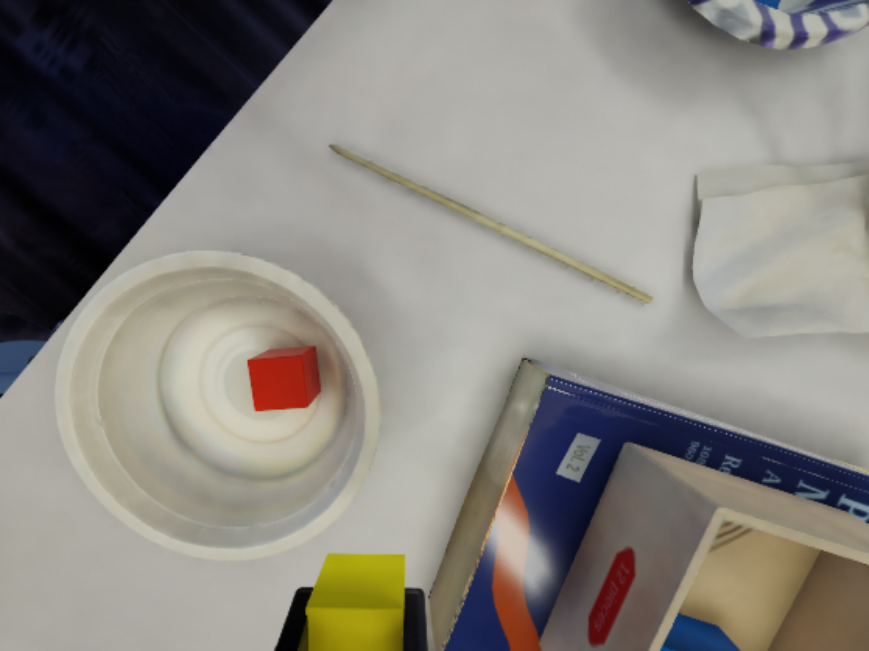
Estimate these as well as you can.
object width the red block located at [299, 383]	38 mm.
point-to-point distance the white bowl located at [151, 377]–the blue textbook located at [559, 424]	228 mm.
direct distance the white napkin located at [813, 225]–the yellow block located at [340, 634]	317 mm.
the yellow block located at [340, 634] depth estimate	114 mm.
